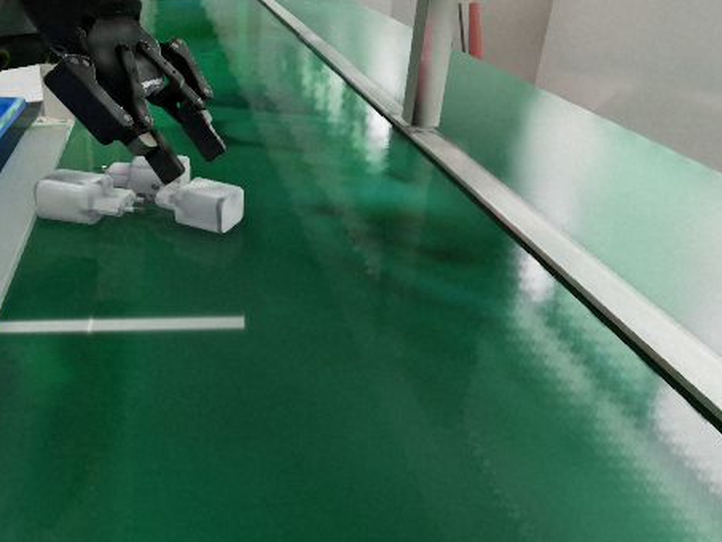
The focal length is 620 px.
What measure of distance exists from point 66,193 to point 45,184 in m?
0.018

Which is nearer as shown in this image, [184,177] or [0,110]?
[184,177]

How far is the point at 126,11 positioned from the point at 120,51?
35 mm

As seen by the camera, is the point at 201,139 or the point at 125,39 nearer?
the point at 125,39

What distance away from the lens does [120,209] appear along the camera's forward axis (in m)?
0.480

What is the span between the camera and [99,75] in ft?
1.464

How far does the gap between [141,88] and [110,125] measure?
1.64 inches

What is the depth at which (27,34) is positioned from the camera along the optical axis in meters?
0.487

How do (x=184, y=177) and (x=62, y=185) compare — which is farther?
(x=184, y=177)

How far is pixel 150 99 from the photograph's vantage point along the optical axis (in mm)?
498

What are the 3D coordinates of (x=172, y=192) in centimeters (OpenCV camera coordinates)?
(-15.5, -6.5, 50.1)

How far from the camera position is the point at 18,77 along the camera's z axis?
801 mm

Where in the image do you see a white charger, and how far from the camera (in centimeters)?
[195,200], 48.3 centimeters

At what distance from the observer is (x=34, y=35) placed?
1.610 feet

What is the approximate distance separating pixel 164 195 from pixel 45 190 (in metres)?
0.086

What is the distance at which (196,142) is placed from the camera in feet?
1.681

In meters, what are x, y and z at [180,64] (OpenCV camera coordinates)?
(-0.155, -0.174, 0.515)

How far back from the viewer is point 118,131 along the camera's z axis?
1.397ft
